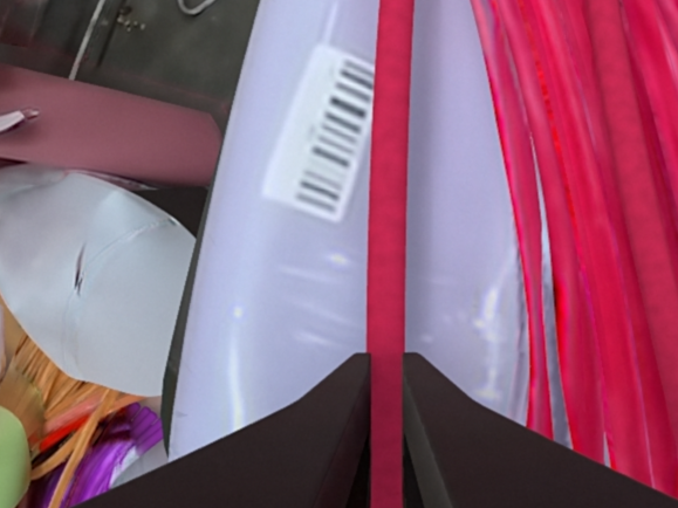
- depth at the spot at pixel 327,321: 14.6 centimeters
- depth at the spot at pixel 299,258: 14.6 centimeters
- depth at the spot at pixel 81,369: 43.7 centimeters
